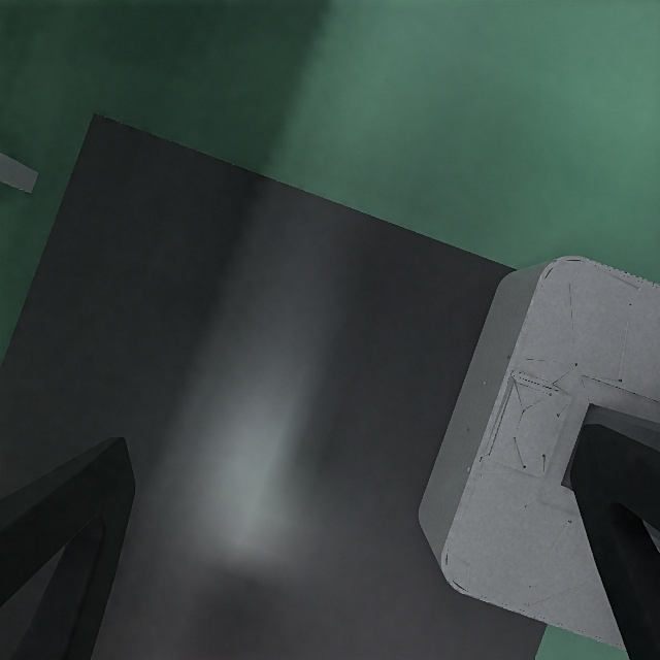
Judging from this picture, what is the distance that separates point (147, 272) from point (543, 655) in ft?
3.317

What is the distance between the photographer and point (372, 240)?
975 millimetres

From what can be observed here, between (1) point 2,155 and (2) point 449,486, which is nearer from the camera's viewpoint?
(2) point 449,486

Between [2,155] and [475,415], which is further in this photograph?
[2,155]

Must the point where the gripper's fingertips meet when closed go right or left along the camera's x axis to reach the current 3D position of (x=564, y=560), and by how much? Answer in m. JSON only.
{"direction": "right", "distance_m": 0.323}

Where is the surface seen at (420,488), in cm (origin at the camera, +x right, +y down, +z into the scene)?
(16.5, 28.9, 97.8)

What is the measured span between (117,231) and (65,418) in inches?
13.87

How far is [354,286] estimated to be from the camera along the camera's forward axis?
3.201ft

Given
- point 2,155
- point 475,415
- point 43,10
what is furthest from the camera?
point 43,10

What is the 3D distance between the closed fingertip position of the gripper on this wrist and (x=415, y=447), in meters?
0.904

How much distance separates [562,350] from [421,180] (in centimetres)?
41.3

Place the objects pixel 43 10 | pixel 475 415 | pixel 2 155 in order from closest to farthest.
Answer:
pixel 475 415, pixel 2 155, pixel 43 10

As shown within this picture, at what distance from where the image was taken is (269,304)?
0.975 meters

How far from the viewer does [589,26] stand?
38.65 inches

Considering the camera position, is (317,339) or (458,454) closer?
(458,454)

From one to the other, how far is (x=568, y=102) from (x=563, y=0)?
18.7cm

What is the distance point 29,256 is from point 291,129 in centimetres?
53.2

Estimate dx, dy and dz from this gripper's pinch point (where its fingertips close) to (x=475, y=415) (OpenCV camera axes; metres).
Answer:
(0.216, 0.104, 0.702)

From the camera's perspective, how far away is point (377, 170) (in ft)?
3.218

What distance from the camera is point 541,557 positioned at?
747 mm

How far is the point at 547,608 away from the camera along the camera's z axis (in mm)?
748

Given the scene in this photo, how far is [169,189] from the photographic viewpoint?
3.192 feet

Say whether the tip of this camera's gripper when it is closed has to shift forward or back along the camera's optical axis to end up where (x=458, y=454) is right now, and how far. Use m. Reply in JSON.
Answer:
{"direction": "forward", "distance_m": 0.719}

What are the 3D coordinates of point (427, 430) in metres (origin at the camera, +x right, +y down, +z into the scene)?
(0.178, 0.184, 0.978)

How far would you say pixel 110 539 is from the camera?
0.097m

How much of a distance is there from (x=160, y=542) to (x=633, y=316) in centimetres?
86.9

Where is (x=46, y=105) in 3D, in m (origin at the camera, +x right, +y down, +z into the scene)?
(-0.517, -0.409, 0.977)
